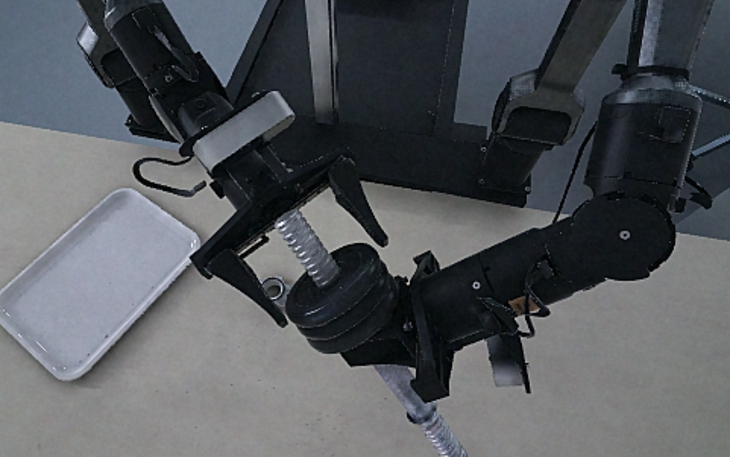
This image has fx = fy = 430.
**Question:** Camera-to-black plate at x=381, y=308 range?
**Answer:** 13.2 inches.

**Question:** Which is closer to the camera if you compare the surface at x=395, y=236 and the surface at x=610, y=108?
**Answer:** The surface at x=610, y=108.

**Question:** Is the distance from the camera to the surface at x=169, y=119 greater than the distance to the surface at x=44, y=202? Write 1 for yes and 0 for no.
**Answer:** 0

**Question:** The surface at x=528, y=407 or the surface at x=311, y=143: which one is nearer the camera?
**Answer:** The surface at x=528, y=407.

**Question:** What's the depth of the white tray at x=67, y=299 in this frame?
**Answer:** 23.7 inches.

